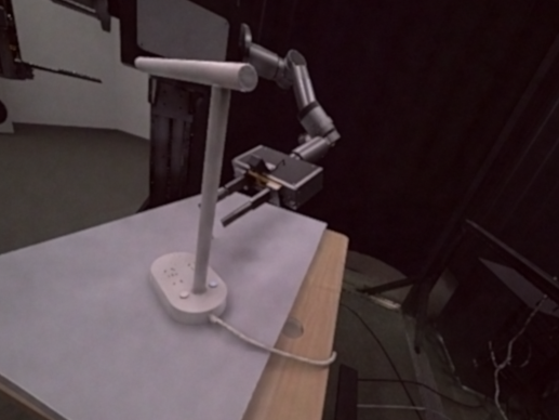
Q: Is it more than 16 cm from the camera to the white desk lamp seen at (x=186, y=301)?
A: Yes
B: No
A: A
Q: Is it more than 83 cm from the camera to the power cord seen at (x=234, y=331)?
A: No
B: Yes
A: A
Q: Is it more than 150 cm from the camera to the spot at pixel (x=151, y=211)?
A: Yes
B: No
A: B
